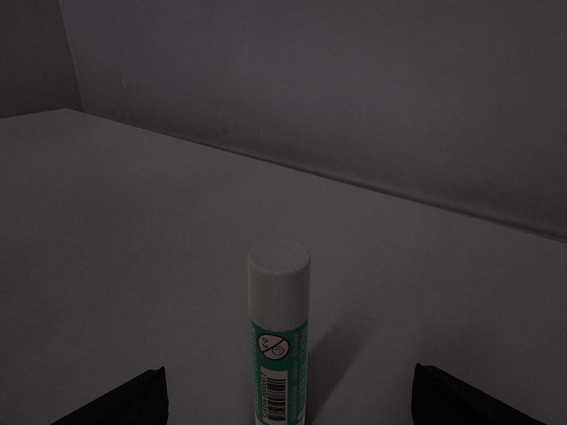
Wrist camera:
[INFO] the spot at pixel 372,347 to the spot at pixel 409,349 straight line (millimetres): 18
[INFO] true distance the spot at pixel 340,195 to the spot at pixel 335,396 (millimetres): 211
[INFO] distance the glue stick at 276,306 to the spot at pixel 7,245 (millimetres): 253
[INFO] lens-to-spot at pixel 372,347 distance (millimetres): 186
